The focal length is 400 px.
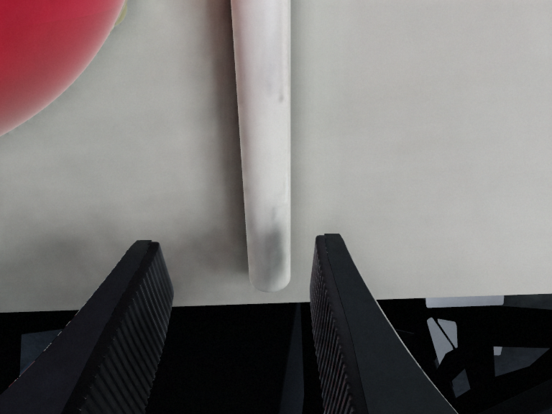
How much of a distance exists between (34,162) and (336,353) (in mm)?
125

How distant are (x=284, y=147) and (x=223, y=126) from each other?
0.024 meters

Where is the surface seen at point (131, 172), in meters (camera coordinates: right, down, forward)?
(-0.050, -0.012, 0.138)

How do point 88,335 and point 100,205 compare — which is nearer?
point 88,335

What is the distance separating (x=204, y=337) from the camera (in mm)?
323

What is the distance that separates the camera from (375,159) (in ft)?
0.398

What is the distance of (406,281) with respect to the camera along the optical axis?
0.142 metres

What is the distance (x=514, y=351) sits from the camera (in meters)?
1.122

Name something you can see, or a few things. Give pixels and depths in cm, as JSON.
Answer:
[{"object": "wooden drumstick", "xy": [271, 188], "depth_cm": 11.5}]

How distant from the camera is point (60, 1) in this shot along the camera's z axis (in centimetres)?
6.3

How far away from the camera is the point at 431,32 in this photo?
0.102 meters

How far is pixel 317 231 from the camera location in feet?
0.451

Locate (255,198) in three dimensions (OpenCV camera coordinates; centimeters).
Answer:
(-0.6, -0.3, 11.8)

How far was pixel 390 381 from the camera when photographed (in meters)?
0.069

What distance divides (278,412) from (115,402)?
202mm

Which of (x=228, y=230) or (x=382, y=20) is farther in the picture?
(x=228, y=230)

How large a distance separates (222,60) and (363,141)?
0.156ft

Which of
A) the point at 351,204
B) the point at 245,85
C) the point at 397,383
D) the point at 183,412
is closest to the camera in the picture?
the point at 397,383
